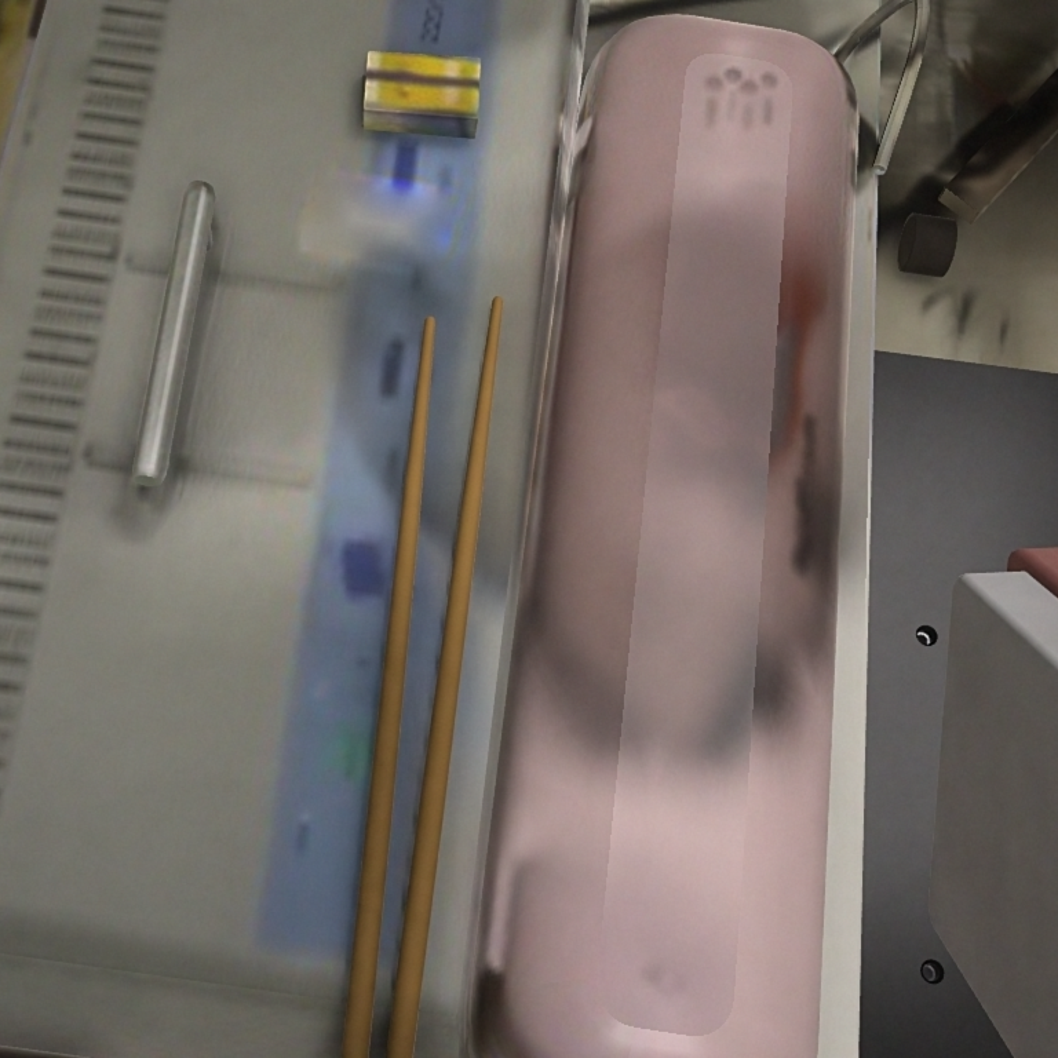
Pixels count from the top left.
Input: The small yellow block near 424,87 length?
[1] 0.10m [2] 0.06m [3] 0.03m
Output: 3
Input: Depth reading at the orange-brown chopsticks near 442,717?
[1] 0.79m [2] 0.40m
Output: 2
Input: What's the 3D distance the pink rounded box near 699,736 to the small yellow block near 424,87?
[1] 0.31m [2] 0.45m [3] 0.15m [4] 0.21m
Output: 4
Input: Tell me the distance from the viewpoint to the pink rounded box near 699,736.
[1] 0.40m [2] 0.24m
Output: 1
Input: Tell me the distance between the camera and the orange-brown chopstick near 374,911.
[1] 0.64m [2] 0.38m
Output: 2
